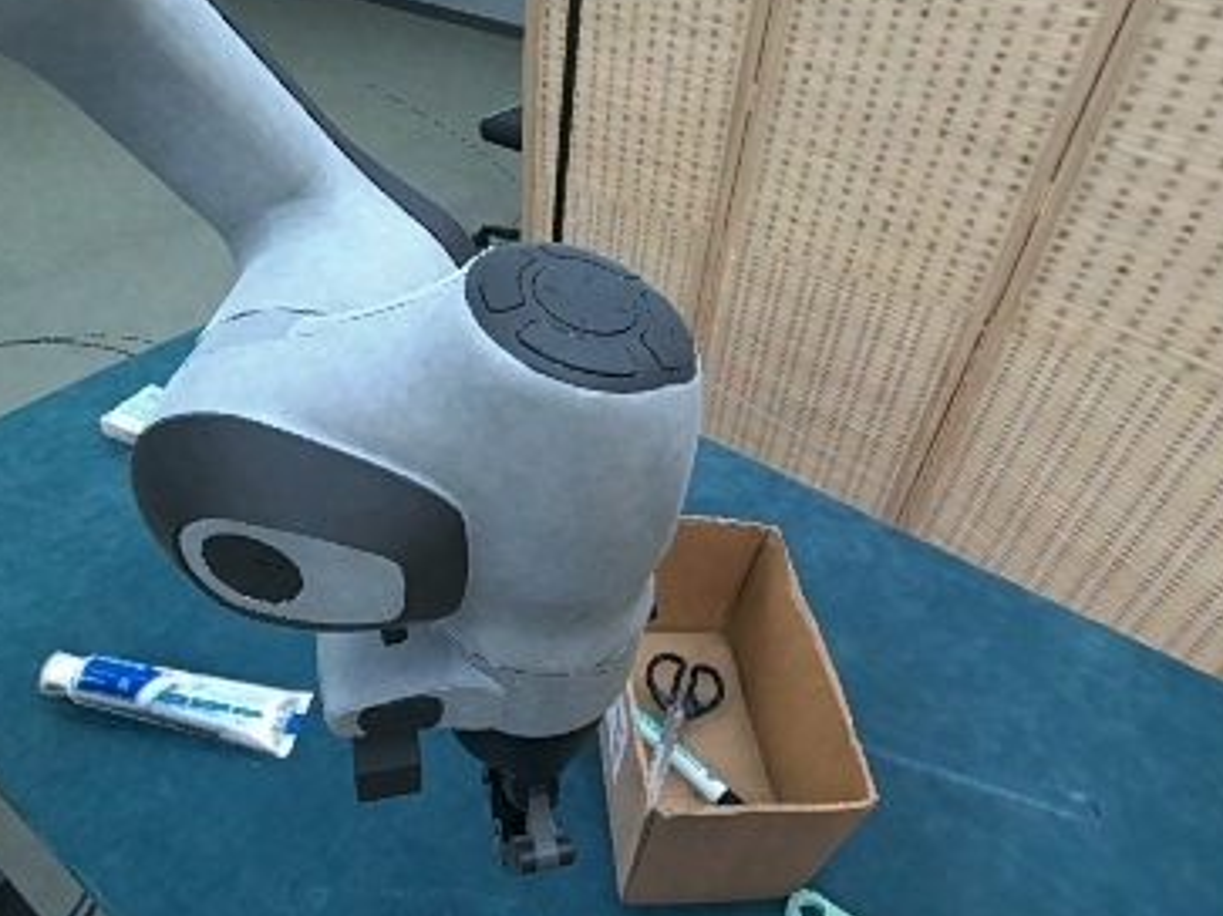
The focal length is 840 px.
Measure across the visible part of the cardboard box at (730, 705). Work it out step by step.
Real span ≈ 27.6 cm
Opposite edges: (707, 515), (755, 898)
Span in the image = √((755 − 707)² + (898 − 515)²) = 386 px
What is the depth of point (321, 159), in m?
0.305
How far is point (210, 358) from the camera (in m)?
0.255
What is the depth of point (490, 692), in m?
0.304
